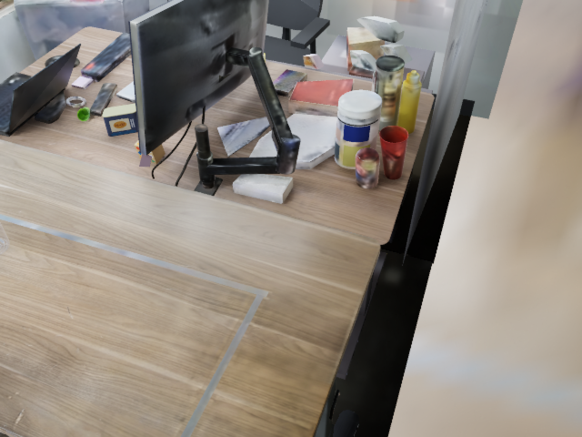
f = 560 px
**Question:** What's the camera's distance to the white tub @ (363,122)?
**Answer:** 1.53 m.

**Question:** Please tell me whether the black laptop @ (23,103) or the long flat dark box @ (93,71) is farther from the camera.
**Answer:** The long flat dark box.

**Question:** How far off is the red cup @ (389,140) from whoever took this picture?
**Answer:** 1.59 m.

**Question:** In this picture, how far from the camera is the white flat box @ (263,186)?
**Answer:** 1.55 m.

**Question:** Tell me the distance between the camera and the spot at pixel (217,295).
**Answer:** 1.28 m.

